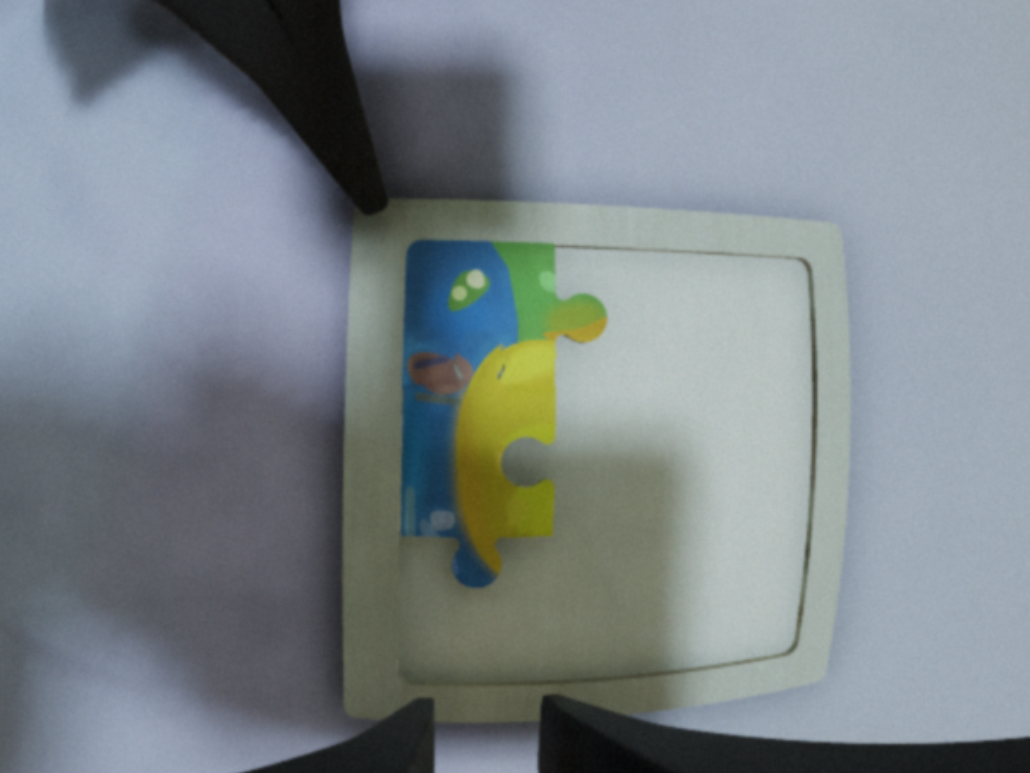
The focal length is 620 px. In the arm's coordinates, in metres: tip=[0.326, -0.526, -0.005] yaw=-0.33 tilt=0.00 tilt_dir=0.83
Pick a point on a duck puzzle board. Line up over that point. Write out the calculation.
Duck puzzle board: pixel (733, 361)
Going straight down, the gripper lands at: (476, 650)
Offset right in the image ~ 0.054 m
Offset up in the image ~ 0.059 m
Image right, in the arm's axes = (cos(yaw), sin(yaw)) = (cos(-0.33), sin(-0.33)) = (0.946, -0.324)
Image up, in the arm's axes = (-sin(yaw), cos(yaw)) = (0.324, 0.946)
Move = offset right * image right + offset up * image up = 0.054 * (0.946, -0.324) + 0.059 * (0.324, 0.946) = (0.070, 0.038) m
Target = tip + move = (0.326, -0.526) + (0.070, 0.038) = (0.396, -0.488) m
Distance to move = sqrt(0.070**2 + 0.038**2) = 0.080 m
Lined up already (within 0.02 m)? 0.080 >= 0.02, so no
